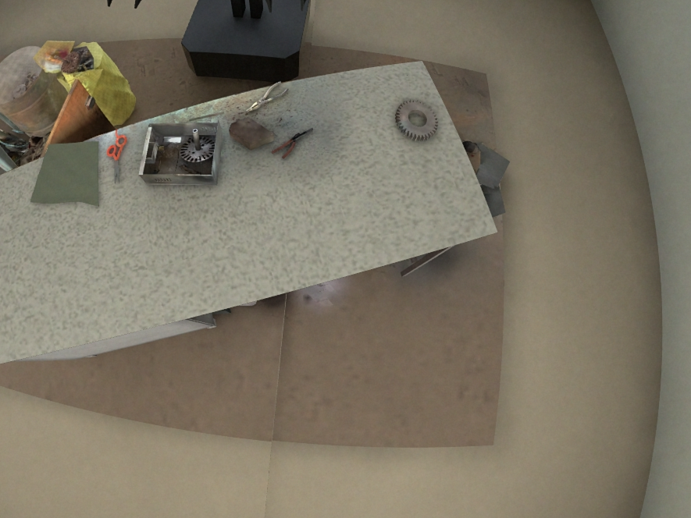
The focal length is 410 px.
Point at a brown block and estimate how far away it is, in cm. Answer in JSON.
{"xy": [240, 134], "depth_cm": 109.6}
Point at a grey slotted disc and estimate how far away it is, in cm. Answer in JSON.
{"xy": [197, 143], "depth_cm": 106.7}
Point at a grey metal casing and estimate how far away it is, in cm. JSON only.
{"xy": [151, 167], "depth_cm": 111.3}
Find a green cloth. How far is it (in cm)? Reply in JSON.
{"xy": [62, 184], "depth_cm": 110.1}
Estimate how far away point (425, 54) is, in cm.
214.4
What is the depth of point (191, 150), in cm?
108.9
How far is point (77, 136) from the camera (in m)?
1.336
